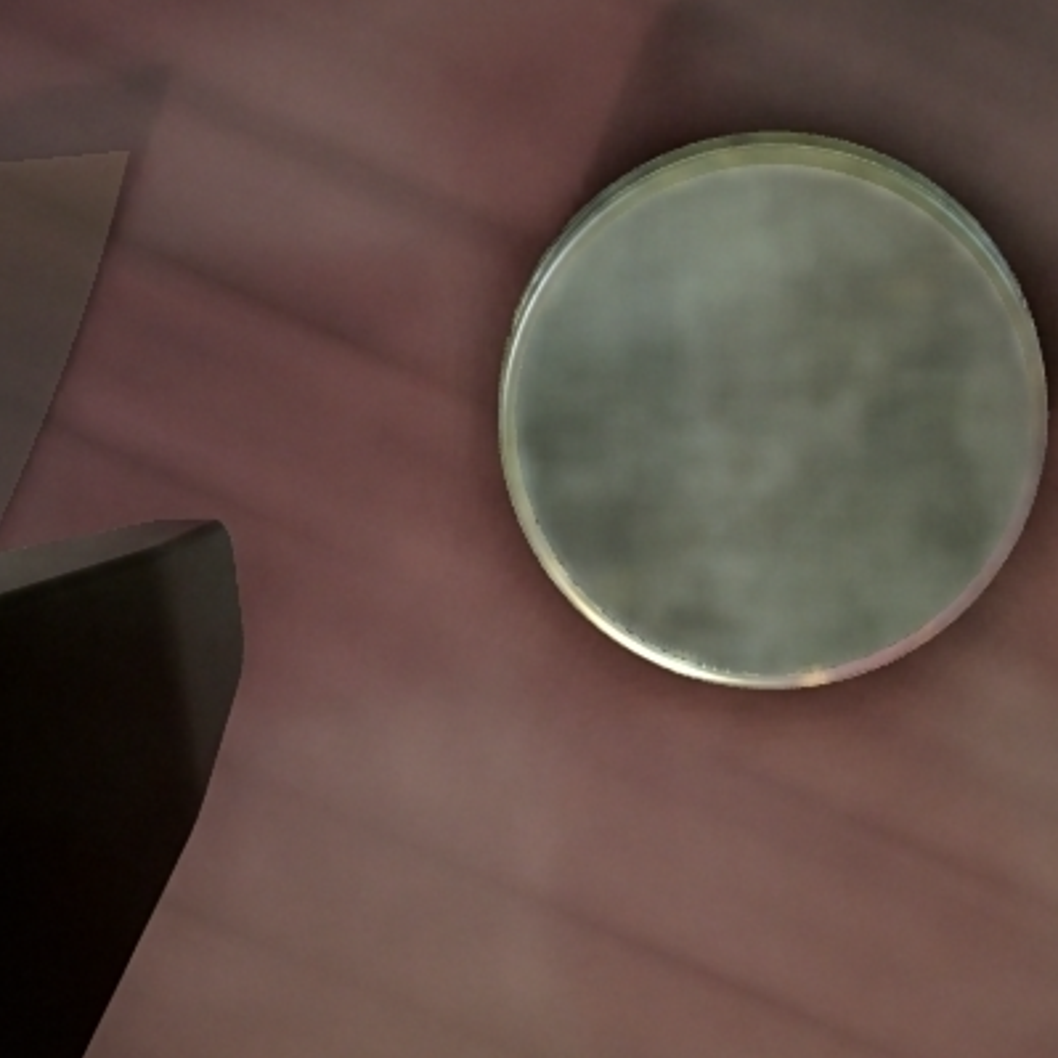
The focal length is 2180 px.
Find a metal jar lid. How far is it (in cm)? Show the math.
Location: (857, 338)
Edges: (772, 133), (772, 689)
Span in pixels = 689 − 133 = 556 px
True span ≈ 4.4 cm
Distance from the camera = focal length × true span / span in pixels = 2180 × 4.4 / 556 = 17.3 cm
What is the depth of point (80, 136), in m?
0.175
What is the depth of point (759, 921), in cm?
18.8
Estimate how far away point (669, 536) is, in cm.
17.1
